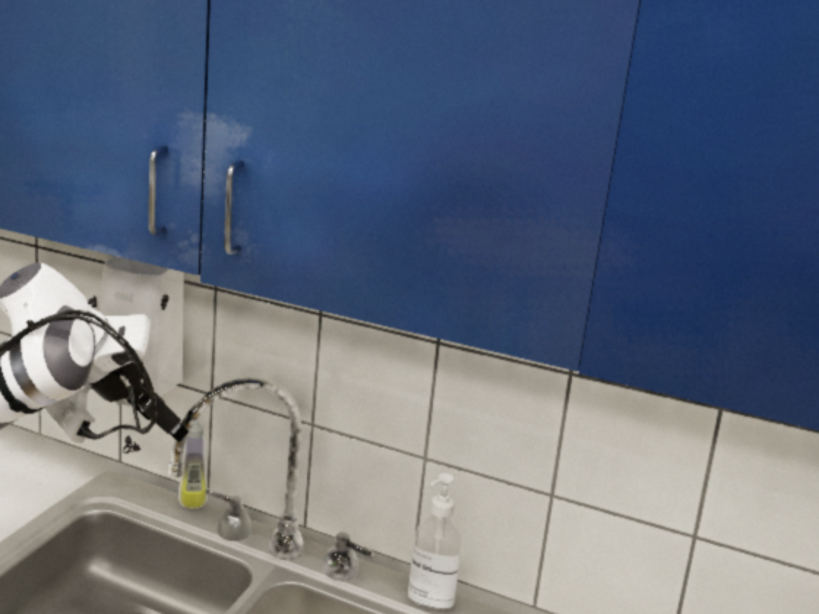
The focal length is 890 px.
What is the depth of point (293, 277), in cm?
102.8
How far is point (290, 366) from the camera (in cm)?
150.7
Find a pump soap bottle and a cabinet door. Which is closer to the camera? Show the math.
Pump soap bottle: at (442, 550), depth ≈ 134.6 cm
Cabinet door: at (108, 146), depth ≈ 110.8 cm
Depths: 110.8 < 134.6
Closer to the camera: cabinet door
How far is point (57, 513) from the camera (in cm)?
155.4
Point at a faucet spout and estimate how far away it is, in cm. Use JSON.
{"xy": [296, 442], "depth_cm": 143.4}
